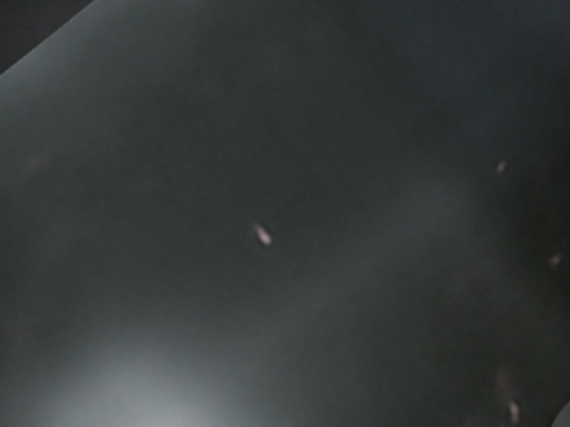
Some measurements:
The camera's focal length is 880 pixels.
the surface at column 395, row 417 distance from lens = 0.360 m
the surface at column 351, row 73 camera depth = 0.381 m
camera-to-surface at column 414, row 371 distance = 0.360 m
the surface at column 317, row 200 camera depth = 0.378 m
viewer distance to the surface at column 216, row 66 = 0.395 m
straight-line distance the surface at column 488, row 425 to the surface at column 395, row 417 = 0.039 m
